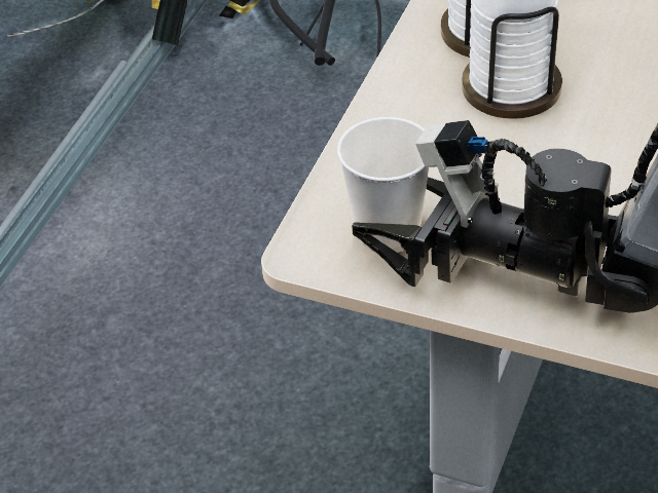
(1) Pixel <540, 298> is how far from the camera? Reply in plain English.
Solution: The z-distance from the camera to pixel <540, 298> is 1.40 m.
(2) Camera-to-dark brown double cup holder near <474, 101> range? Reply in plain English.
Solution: Seen from the camera, the dark brown double cup holder near <474, 101> lies at a depth of 1.59 m.
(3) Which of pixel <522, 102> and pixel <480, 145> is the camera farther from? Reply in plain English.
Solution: Looking at pixel <522, 102> and pixel <480, 145>, the one further back is pixel <522, 102>.
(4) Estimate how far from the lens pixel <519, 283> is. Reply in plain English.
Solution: The range from the camera to pixel <519, 283> is 1.42 m.
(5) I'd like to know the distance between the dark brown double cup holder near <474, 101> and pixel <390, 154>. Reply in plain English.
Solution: The actual distance between the dark brown double cup holder near <474, 101> and pixel <390, 154> is close to 0.18 m.
